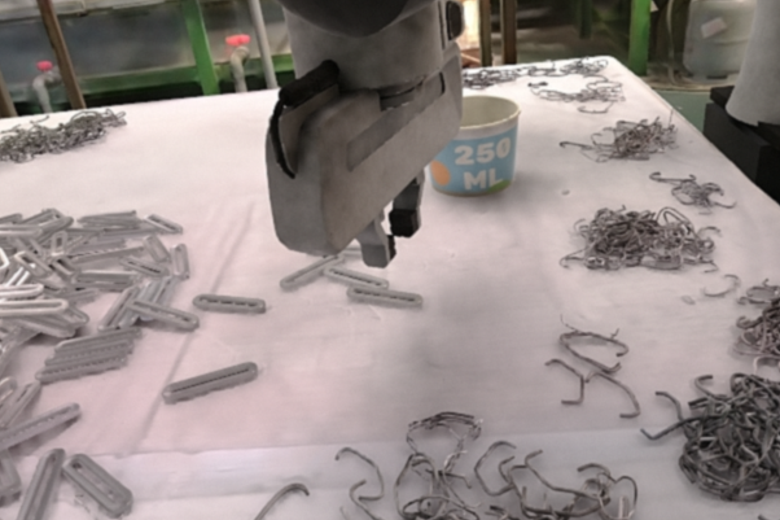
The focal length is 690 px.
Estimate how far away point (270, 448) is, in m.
0.379
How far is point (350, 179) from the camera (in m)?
0.369
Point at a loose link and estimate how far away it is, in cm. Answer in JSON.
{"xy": [165, 394], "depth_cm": 42.3}
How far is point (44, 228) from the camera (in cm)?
64.0
